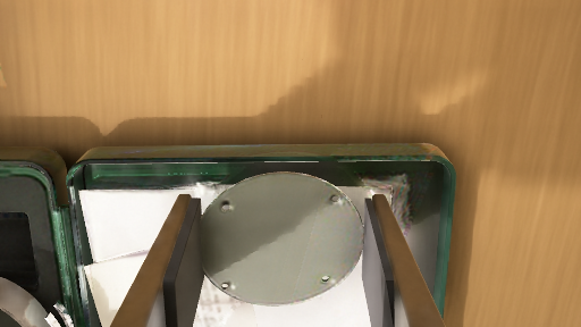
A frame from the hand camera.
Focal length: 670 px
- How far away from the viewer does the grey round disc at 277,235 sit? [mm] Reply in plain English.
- Depth: 210 millimetres.
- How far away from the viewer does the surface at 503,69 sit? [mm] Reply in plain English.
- Depth: 229 millimetres.
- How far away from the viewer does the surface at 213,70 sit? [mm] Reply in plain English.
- Depth: 229 millimetres.
